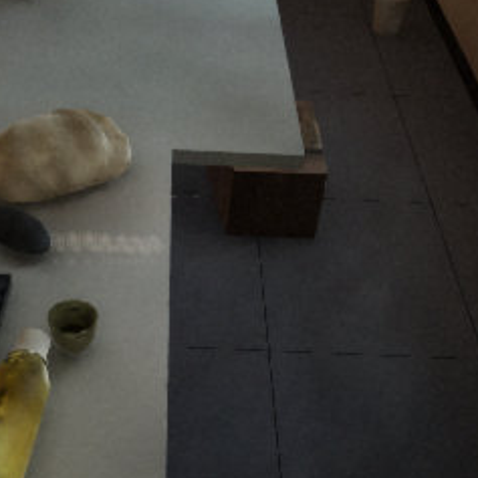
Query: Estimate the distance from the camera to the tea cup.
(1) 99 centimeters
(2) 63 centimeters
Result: (1) 99 centimeters
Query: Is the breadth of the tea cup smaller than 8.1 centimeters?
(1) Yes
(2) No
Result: (1) Yes
